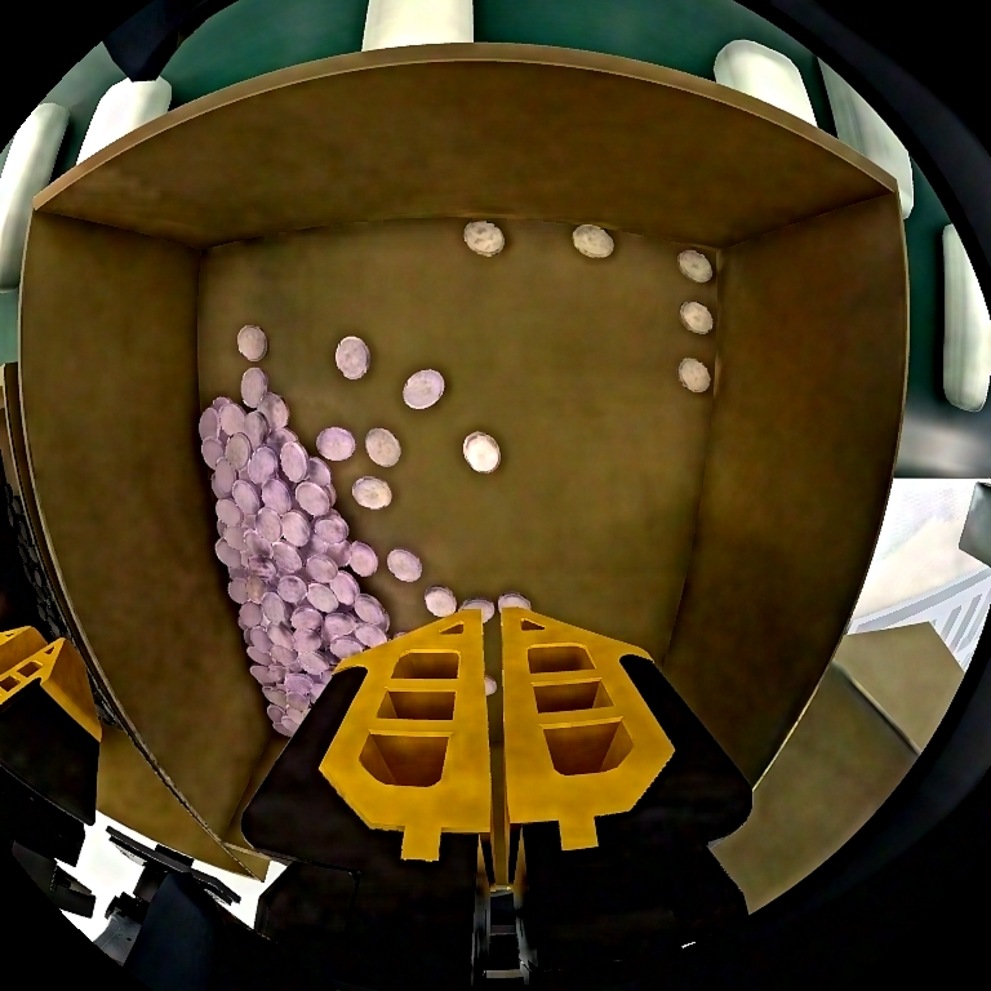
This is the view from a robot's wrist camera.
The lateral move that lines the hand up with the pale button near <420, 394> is 19 millimeters to the left.
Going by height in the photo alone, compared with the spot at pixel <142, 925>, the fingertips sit higher.
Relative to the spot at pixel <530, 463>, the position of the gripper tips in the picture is lower.
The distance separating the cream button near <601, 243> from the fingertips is 107 millimeters.
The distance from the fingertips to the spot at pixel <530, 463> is 50 millimeters.
